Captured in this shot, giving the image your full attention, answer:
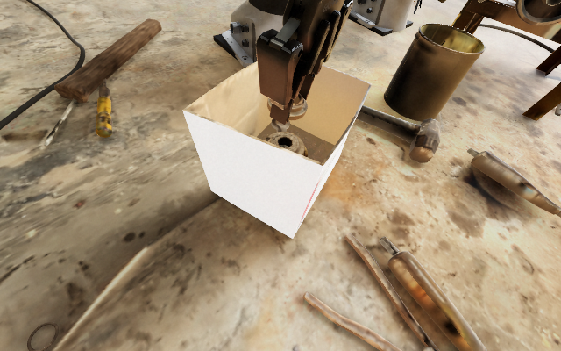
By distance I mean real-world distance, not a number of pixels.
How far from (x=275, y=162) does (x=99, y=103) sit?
35.9cm

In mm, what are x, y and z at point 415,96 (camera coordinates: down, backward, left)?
(-151, -429, -256)

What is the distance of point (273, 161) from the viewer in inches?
7.97

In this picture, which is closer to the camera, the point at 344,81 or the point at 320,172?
the point at 320,172

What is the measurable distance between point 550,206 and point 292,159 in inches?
16.66

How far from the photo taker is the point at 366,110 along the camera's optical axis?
417 mm

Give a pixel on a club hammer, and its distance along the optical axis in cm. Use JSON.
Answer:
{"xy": [406, 131], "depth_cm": 39.5}

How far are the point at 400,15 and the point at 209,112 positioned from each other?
743mm

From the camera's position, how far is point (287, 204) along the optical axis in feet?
0.796

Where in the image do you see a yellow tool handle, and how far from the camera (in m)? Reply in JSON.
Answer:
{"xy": [105, 101], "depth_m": 0.380}

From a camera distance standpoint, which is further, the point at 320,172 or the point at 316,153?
the point at 316,153

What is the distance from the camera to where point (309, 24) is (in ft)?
0.521

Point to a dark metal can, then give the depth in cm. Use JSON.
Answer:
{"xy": [419, 93], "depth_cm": 42.1}

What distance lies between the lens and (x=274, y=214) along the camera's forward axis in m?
0.271

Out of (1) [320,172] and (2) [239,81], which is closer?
(1) [320,172]

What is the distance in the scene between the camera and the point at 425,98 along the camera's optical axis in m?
0.423

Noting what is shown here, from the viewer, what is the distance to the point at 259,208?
0.915ft

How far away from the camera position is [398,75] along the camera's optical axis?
44.5 centimetres

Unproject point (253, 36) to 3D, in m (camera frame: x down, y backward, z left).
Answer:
(-0.284, -0.460, 0.055)

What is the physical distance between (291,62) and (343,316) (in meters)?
0.249
